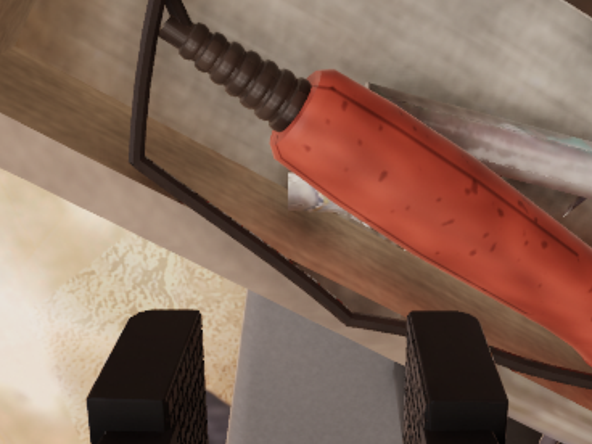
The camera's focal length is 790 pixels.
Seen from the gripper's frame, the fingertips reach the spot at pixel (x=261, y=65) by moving 15 mm left, 17 mm up and 123 mm forward.
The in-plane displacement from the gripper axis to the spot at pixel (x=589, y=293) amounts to 77 mm right and 49 mm down.
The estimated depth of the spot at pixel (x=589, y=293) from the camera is 226 mm.
